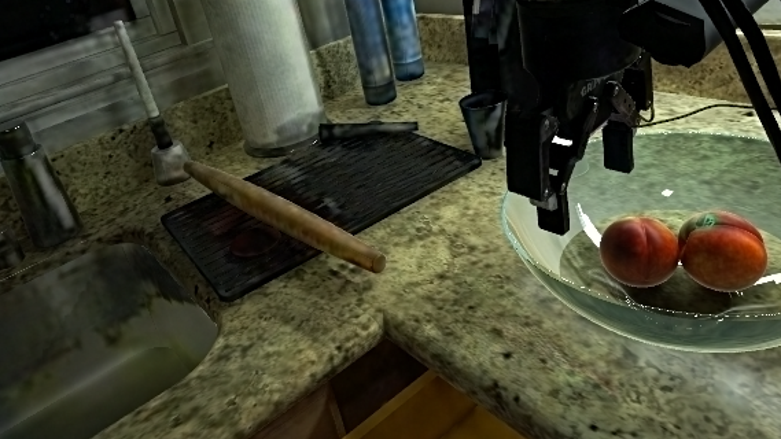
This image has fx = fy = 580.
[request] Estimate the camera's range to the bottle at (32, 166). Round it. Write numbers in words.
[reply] thirty-four inches
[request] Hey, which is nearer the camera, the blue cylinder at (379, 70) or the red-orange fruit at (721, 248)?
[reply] the red-orange fruit
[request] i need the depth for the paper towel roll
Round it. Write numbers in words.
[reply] thirty-nine inches
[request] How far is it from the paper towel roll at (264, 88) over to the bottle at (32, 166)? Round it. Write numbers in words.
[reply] fifteen inches
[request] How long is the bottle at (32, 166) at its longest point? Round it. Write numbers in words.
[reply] eight inches
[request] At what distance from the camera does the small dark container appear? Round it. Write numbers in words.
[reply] thirty-two inches
